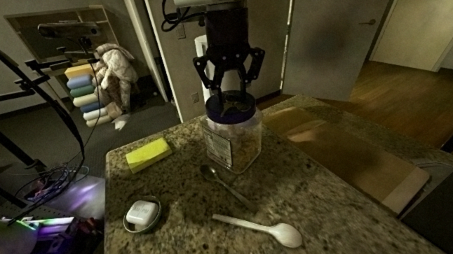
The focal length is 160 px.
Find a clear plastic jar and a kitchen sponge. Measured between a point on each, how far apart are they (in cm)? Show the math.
Clear plastic jar: pixel (222, 143), depth ≈ 37.7 cm
Kitchen sponge: pixel (140, 162), depth ≈ 45.4 cm
Difference in the image plane ≈ 23.3 cm
Depth difference = 45.4 - 37.7 = 7.7 cm
Total distance = sqrt(difference in the image plane^2 + depth difference^2) = sqrt(23.3^2 + 7.7^2) = 24.5 cm
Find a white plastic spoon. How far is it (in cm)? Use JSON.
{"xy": [278, 231], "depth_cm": 29.7}
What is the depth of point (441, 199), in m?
0.304
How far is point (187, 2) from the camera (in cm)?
21.0
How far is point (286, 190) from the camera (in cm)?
37.1
